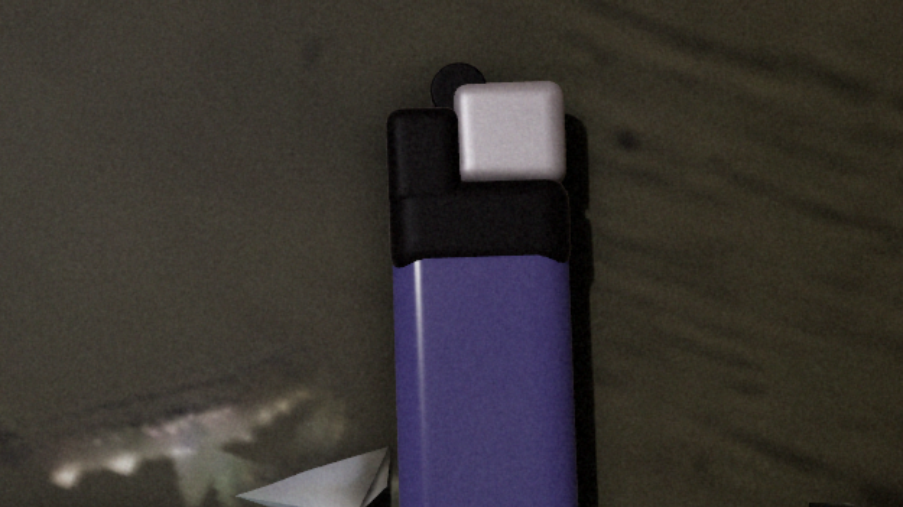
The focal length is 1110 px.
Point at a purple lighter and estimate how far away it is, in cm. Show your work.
Pixel: (494, 426)
Endpoints: (396, 382), (573, 375)
Size in pixels = √((573 - 396)² + (382 - 375)²) = 177 px
True size ≈ 2.2 cm
Distance = focal length · true size / size in pixels = 1110 · 2.2 / 177 = 13.8 cm
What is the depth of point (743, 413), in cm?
14.6
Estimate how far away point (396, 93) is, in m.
0.148
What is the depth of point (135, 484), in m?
0.144
